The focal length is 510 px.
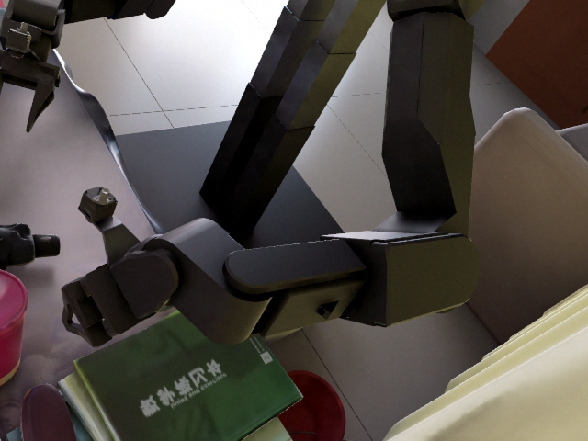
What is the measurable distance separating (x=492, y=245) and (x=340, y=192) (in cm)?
56.9

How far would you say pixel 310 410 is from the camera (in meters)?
1.314

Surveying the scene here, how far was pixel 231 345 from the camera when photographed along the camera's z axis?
2.499ft

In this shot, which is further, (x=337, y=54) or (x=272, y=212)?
(x=272, y=212)

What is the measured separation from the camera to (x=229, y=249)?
1.472 ft

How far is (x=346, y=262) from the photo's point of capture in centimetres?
48.9

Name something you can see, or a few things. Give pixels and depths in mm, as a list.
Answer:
- book (87, 409): 631 mm

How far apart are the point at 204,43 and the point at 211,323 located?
1.980 meters

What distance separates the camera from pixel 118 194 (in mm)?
896

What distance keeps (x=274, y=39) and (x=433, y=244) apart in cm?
59.4

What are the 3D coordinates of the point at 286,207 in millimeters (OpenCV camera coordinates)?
(-21, -36, 1382)

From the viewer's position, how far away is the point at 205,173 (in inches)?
52.43

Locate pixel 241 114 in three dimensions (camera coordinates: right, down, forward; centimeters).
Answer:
(-11.3, -22.6, 108.3)

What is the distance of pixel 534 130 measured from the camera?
1538 millimetres

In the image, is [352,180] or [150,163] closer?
[150,163]

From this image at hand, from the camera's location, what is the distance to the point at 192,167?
4.345ft

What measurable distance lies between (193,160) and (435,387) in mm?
977

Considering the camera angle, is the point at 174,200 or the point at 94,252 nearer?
the point at 94,252
